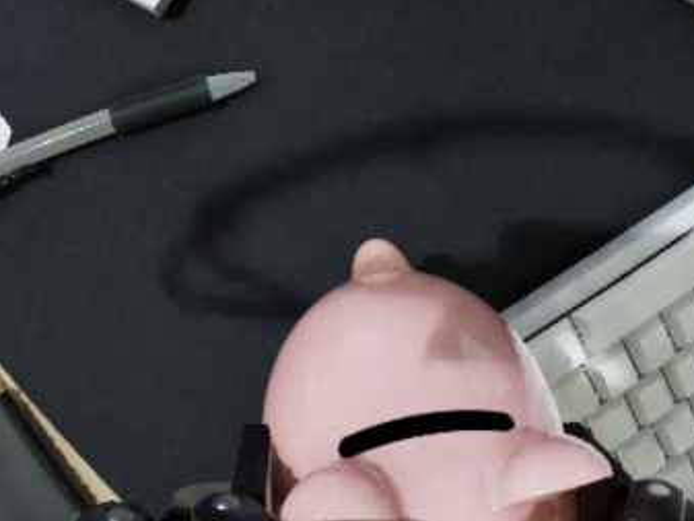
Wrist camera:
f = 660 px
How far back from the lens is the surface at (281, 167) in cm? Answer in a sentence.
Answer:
The surface at (281, 167) appears at a camera distance of 24.8 cm.
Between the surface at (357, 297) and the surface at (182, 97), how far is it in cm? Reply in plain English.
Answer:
Straight-line distance, the surface at (182, 97) to the surface at (357, 297): 11.6 cm.
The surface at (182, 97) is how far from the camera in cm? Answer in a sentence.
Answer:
The surface at (182, 97) lies at roughly 23.1 cm from the camera.
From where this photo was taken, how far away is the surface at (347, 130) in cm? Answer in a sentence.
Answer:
The surface at (347, 130) lies at roughly 24.8 cm from the camera.
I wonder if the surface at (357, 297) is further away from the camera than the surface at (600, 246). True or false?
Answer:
False
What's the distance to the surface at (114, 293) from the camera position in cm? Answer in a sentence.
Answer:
The scene depth at the surface at (114, 293) is 25.0 cm.
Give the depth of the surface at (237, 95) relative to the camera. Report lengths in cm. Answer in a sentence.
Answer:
The surface at (237, 95) lies at roughly 24.3 cm from the camera.
